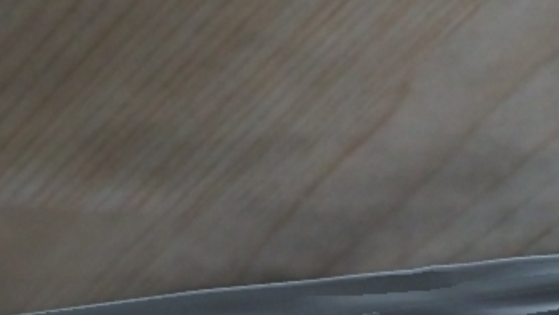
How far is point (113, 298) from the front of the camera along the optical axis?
131 millimetres

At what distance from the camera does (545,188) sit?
0.418 feet

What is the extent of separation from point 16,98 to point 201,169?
36mm

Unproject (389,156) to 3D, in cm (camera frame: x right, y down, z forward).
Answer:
(2.2, 0.0, 12.6)

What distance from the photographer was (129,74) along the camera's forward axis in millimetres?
123

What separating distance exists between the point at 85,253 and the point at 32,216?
0.040ft

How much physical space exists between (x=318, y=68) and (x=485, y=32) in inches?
1.30

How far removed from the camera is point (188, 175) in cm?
12.6

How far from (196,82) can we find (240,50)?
10 millimetres

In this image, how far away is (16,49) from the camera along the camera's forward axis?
0.122 metres

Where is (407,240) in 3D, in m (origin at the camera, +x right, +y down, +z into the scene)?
(0.027, 0.017, 0.129)

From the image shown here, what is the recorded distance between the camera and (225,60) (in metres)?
0.123

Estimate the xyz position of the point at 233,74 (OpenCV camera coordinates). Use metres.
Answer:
(-0.008, -0.016, 0.123)

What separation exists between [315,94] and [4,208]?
2.53 inches

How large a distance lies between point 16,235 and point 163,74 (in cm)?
4.3

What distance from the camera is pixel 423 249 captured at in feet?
0.425

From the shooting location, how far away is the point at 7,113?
124 millimetres

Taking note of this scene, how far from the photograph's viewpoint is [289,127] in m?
0.125
